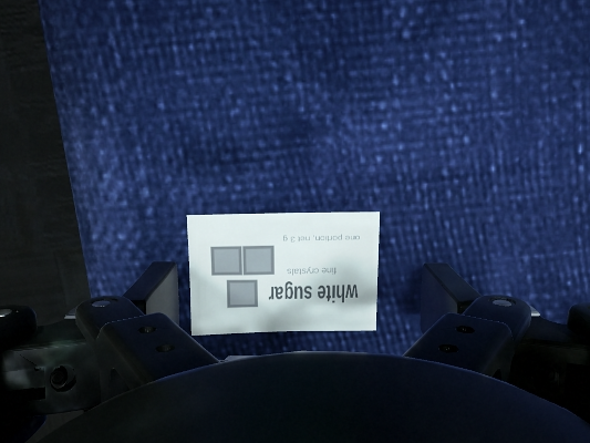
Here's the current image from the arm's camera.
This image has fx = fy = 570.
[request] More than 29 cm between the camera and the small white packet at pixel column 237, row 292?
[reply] No
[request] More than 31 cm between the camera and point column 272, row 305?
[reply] No
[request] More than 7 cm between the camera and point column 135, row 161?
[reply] Yes
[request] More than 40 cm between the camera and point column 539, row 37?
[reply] No
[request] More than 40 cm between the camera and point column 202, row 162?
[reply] No
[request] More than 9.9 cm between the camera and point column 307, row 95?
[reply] Yes
